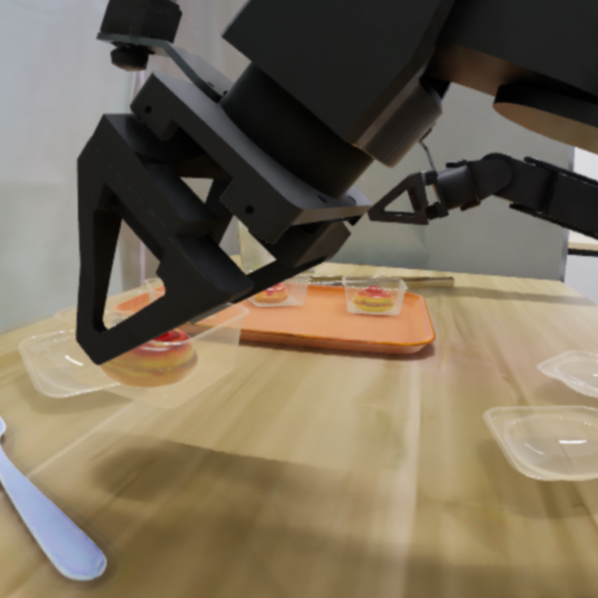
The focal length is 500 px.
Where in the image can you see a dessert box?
(360,300)

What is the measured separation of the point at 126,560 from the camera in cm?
15.5

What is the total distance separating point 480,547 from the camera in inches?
6.63

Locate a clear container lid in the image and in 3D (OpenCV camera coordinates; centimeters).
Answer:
[538,440], at (12.8, 7.8, 24.2)

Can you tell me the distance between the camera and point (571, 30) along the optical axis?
11.2 centimetres

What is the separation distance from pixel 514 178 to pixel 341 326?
340 millimetres

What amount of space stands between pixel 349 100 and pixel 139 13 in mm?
109

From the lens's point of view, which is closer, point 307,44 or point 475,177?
point 307,44

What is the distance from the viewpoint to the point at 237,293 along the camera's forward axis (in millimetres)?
139

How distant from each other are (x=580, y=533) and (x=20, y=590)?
20.9 cm

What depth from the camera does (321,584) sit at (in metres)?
0.15

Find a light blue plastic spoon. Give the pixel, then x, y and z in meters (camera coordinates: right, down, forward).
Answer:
(53,528), at (-0.091, 0.087, 0.159)

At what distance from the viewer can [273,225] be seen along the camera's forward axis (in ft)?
0.43

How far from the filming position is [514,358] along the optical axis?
0.40m

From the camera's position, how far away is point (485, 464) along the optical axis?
231mm

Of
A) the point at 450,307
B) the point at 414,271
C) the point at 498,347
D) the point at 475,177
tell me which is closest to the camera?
the point at 498,347

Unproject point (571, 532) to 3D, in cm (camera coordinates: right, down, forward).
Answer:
(11.0, 9.8, 17.1)

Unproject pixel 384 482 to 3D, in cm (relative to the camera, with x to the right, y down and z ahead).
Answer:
(3.8, 8.4, 21.7)

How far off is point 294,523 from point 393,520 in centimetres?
4.0

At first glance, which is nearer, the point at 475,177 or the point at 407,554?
the point at 407,554
